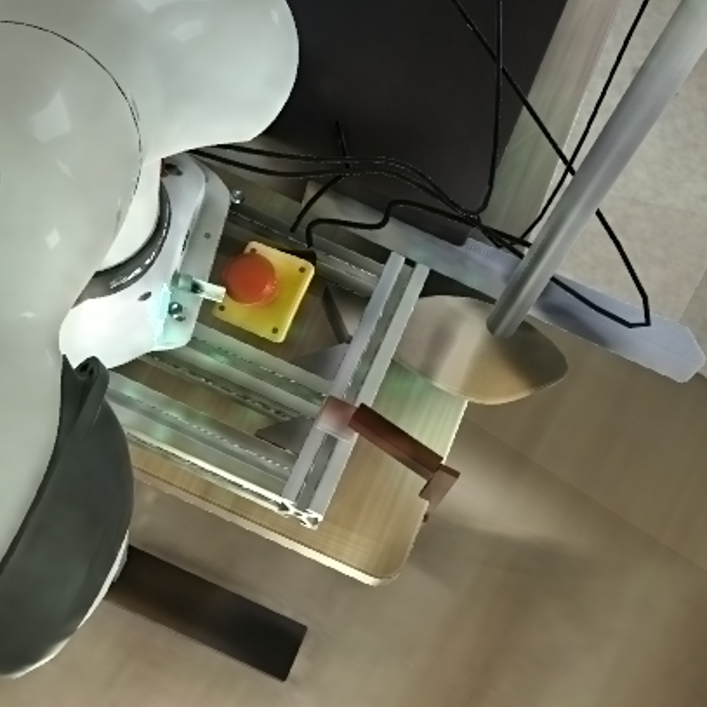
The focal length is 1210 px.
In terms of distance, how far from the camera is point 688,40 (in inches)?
28.55

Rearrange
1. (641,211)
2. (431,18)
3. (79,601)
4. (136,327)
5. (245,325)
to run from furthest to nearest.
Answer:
(641,211) > (431,18) > (245,325) > (136,327) > (79,601)

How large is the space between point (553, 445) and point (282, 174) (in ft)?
3.253

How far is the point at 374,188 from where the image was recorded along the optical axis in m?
1.062

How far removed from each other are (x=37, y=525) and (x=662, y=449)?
163.0cm

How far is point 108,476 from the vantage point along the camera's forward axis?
17.02 inches

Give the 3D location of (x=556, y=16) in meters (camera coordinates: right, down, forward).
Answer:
(0.202, -0.335, 1.190)

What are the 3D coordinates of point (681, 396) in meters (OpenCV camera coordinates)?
(0.530, 0.070, 1.970)

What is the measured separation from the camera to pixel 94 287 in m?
0.844

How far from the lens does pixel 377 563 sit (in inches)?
39.06

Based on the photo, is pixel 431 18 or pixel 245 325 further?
pixel 431 18

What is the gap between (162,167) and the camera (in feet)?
2.904

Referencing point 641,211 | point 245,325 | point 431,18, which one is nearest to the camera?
point 245,325

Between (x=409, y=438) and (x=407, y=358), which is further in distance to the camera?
(x=407, y=358)

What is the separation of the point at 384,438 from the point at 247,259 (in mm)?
179

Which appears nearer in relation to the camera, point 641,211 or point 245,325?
point 245,325

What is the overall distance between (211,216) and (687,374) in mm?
450

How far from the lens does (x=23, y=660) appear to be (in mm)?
424

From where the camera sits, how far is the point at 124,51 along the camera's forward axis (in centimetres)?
53.1

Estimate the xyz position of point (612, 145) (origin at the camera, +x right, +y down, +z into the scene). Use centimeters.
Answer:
(17.8, -14.3, 82.7)

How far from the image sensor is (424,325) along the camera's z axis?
1082 mm

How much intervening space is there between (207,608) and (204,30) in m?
1.094

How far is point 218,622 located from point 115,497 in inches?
46.71
